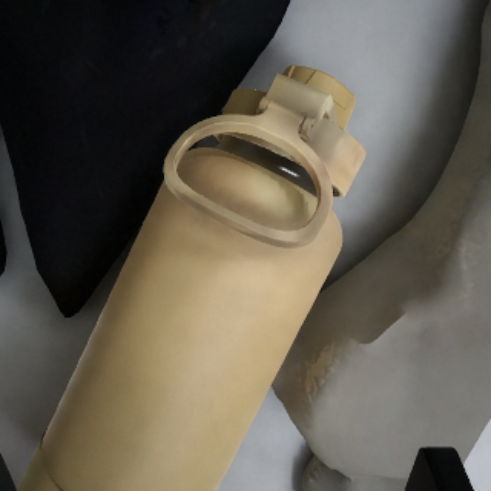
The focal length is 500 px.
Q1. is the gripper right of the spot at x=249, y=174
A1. no

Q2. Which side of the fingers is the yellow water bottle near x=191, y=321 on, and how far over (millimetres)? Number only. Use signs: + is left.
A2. 10

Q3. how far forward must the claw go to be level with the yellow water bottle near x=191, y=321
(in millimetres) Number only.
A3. 77

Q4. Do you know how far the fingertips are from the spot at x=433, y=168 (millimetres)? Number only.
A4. 226

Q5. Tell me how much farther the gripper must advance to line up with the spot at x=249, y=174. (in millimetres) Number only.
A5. 109

